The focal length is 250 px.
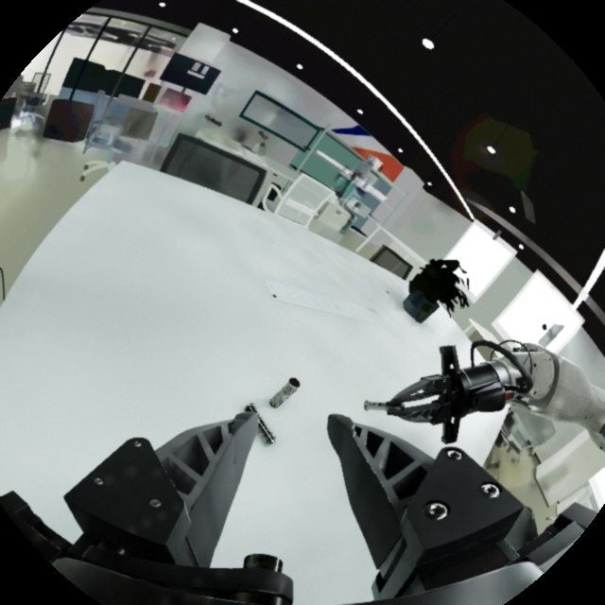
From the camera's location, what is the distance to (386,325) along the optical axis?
812mm

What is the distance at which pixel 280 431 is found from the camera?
305 mm

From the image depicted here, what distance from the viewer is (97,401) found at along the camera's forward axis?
18.9 centimetres

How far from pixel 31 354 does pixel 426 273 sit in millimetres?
1125

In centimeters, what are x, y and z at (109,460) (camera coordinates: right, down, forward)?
(-4.5, 3.7, 3.8)

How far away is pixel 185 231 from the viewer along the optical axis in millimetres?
535

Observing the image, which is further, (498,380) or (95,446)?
(498,380)

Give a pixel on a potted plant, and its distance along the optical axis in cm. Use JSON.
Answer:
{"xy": [434, 286], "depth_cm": 94.7}

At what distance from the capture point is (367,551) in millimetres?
205

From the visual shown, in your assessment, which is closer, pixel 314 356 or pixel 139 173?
pixel 314 356

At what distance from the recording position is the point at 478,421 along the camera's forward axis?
2.291ft

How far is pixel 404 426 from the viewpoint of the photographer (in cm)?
45.5

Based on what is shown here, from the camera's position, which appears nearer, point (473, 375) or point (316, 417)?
point (473, 375)

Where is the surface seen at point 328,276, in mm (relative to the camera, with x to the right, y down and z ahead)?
(87, -87, 835)

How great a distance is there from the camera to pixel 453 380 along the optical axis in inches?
11.70

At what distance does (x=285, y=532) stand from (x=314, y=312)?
469mm

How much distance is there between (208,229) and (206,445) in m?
0.628

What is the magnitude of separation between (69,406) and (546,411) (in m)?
0.641
